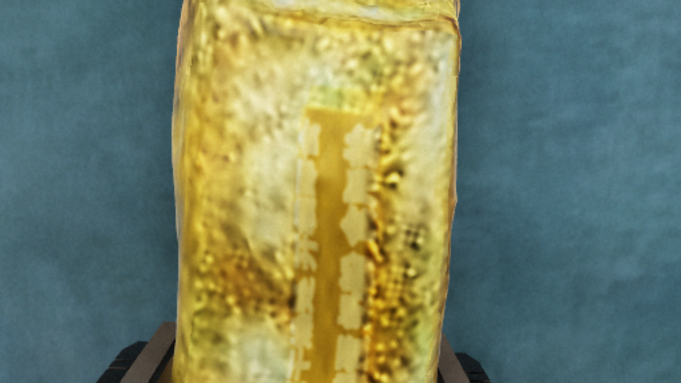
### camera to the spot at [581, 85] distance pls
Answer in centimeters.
16cm

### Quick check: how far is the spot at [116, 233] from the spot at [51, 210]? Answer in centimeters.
2cm

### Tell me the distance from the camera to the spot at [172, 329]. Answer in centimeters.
14cm

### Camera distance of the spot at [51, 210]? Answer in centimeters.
17cm

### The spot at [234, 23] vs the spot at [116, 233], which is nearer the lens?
the spot at [234, 23]

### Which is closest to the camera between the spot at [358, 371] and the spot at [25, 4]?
the spot at [358, 371]

